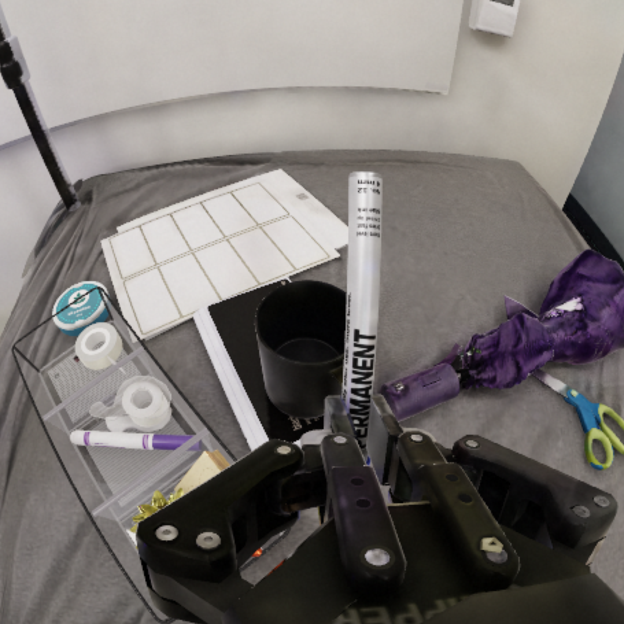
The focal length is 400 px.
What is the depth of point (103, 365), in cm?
41.8
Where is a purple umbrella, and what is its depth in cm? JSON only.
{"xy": [612, 312], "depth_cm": 35.0}
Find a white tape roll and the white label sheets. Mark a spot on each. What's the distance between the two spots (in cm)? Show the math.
White tape roll: at (139, 403), depth ≈ 37.1 cm
White label sheets: at (224, 240), depth ≈ 52.3 cm
Difference across the image ≈ 21.5 cm
Depth difference = 52.3 − 37.1 = 15.2 cm
Straight-line distance = √(difference across the image² + depth difference²) = √(21.5² + 15.2²) = 26.3 cm
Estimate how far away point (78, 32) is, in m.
0.43
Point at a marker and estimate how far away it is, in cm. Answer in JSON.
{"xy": [360, 218], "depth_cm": 13.7}
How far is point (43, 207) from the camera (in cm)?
70.8
